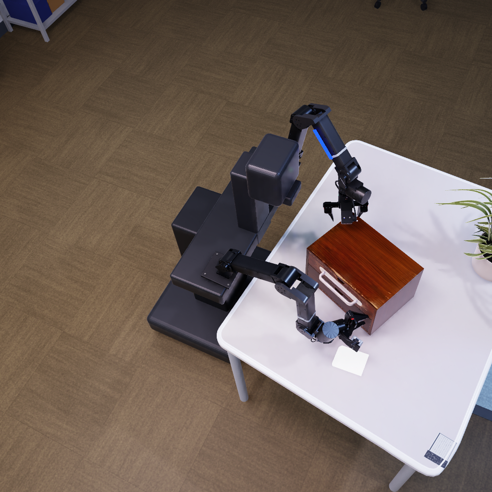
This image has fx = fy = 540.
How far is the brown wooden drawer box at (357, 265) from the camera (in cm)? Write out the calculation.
Actual size ~ 40.8 cm
Edge pixels: (323, 234), (402, 307)
Size in the image = sqrt((402 - 323)**2 + (307 - 234)**2) = 108 px
Depth = focal length * actual size / size in the image = 540 * 40.8 / 108 = 204.0 cm
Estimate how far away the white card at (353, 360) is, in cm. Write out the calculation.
Actual size ~ 11.3 cm
Edge pixels: (335, 354), (365, 365)
Size in the image = sqrt((365 - 335)**2 + (365 - 354)**2) = 32 px
Depth = focal length * actual size / size in the image = 540 * 11.3 / 32 = 190.7 cm
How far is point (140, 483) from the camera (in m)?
2.52
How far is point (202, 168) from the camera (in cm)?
357.4
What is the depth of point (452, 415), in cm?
186.2
